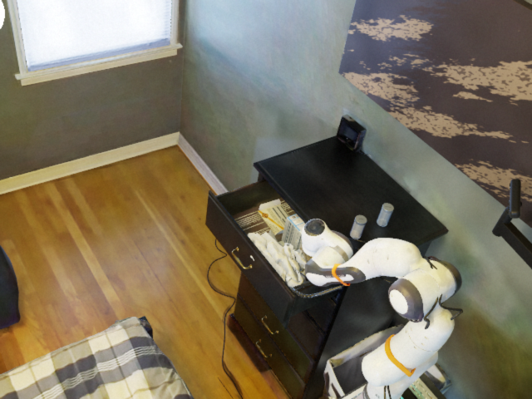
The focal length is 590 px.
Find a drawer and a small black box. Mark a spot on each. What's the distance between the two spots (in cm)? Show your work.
Drawer: at (295, 390), depth ≈ 282.4 cm
Small black box: at (347, 131), depth ≈ 260.5 cm
Difference across the image ≈ 123.0 cm
Depth difference = 282.4 - 260.5 = 21.9 cm
Straight-line distance = √(difference across the image² + depth difference²) = √(123.0² + 21.9²) = 124.9 cm
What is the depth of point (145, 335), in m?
2.484
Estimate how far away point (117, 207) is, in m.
3.804
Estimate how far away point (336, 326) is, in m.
2.411
